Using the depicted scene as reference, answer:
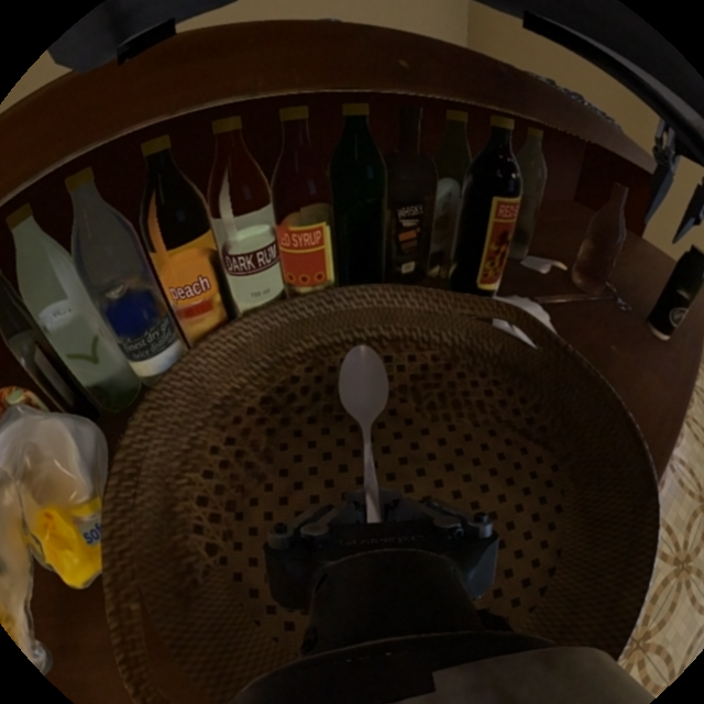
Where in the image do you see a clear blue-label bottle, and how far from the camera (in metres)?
(129,321), 0.260 metres

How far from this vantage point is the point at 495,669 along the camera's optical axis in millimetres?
19

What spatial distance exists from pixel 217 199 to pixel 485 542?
1.098 feet

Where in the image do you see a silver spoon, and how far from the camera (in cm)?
(359, 378), 27.5 cm

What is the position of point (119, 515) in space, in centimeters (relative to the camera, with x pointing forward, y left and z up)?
(17.0, 18.7, -12.7)

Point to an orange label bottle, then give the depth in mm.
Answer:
(197, 283), 292 mm

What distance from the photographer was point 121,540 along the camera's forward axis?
0.156 metres

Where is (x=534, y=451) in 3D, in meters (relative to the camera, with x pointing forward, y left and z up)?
(0.255, -0.180, -0.097)

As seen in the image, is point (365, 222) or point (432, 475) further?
point (365, 222)

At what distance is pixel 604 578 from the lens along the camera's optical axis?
0.131 metres

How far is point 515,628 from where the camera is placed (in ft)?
0.466

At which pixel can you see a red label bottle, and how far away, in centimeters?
[304, 204], 29.4 centimeters

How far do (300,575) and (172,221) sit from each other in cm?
29.6

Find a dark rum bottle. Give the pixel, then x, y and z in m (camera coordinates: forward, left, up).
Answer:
[253, 241], at (0.298, 0.104, 0.116)

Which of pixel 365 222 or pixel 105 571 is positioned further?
pixel 365 222

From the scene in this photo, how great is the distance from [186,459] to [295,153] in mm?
319

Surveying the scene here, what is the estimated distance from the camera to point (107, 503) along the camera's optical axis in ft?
0.555

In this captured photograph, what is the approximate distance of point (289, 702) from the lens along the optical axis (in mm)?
19

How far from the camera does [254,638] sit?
0.148 m

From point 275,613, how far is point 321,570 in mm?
164

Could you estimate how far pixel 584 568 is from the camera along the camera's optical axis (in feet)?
0.500

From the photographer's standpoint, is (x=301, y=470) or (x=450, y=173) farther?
(x=450, y=173)
